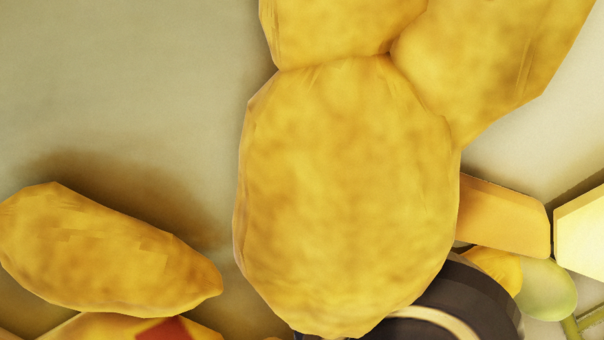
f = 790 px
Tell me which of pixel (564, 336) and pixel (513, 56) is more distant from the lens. Pixel (564, 336) is the farther one.
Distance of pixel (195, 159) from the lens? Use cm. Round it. Approximately 22cm.
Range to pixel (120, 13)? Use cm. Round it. Roughly 20cm.
